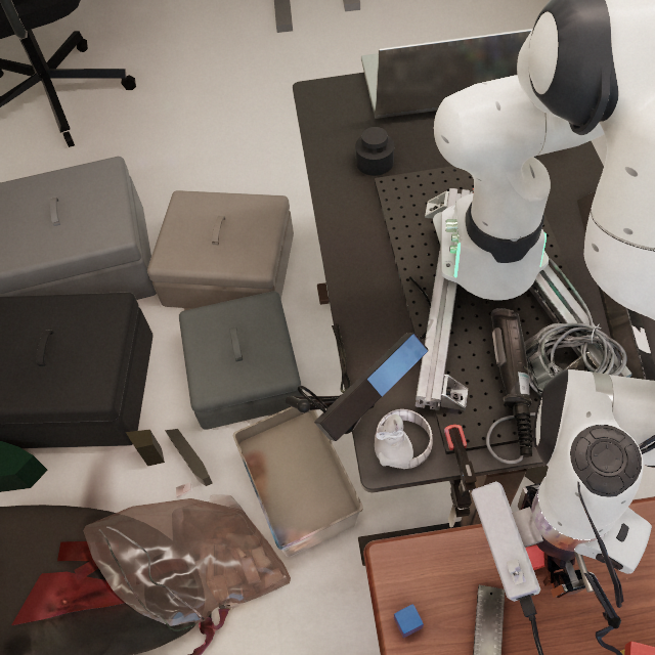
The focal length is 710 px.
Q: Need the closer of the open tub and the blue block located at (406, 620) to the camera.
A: The blue block.
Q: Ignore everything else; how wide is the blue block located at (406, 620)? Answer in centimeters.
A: Approximately 3.5cm.
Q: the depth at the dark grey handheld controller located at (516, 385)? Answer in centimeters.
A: Approximately 113.2cm.
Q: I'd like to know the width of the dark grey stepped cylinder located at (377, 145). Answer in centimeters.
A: Approximately 7.9cm.
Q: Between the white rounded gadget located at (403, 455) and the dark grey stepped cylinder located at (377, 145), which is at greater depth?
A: The dark grey stepped cylinder.
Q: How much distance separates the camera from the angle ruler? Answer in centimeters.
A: Approximately 97.1cm.
